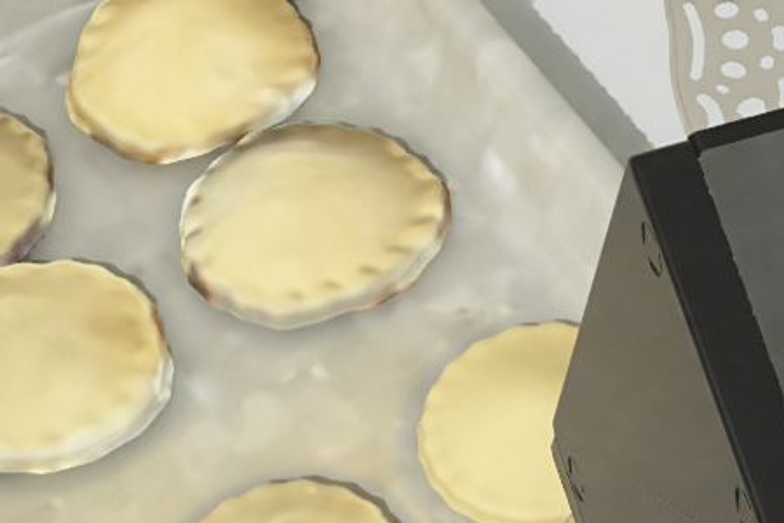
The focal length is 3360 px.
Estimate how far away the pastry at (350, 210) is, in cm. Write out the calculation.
True size ≈ 5.7 cm
Endpoints: (181, 253), (447, 187)
Apparent size = √((447 - 181)² + (253 - 187)²) = 274 px
Distance = focal length × true size / apparent size = 3360 × 5.7 / 274 = 69.9 cm
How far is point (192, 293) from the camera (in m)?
0.70
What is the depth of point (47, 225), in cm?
71.3
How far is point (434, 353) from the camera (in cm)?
68.3
